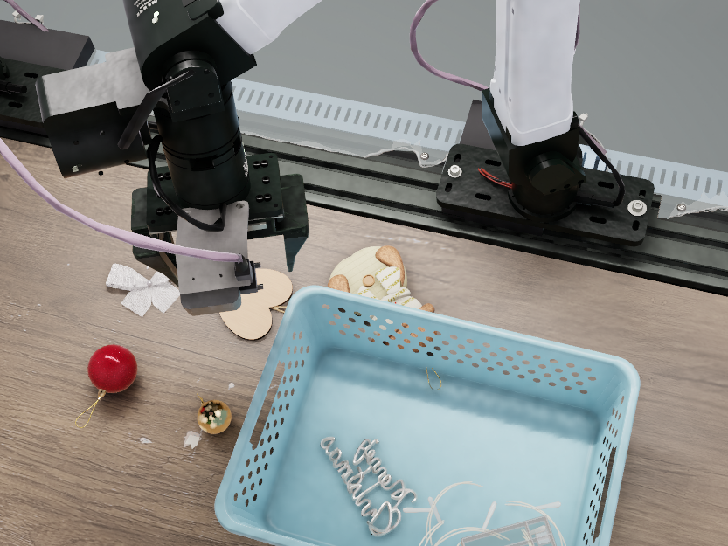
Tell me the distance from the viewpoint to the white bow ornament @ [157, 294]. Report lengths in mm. ~997 mm
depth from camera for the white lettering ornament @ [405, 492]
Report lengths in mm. ~880 mm
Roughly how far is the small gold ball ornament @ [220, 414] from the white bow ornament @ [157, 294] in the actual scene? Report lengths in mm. ~155 mm
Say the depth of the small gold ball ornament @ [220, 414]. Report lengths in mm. ~908 mm
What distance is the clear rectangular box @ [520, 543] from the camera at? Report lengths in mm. ~839 mm
